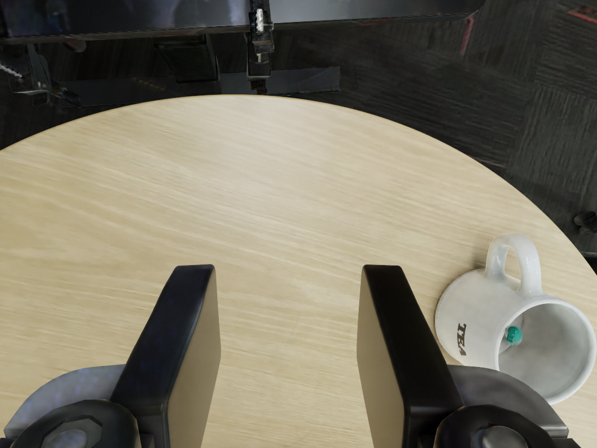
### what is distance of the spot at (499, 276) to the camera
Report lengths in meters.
0.430 meters, roughly.

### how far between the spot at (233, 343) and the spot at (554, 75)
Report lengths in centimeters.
About 119.5 centimeters, straight-line.

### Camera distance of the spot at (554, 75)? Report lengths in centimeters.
I'd say 124.1 centimeters.

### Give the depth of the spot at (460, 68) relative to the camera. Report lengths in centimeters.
Roughly 121.1 centimeters.

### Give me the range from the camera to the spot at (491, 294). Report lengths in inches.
It's 15.9 inches away.

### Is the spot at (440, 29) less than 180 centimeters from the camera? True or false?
true

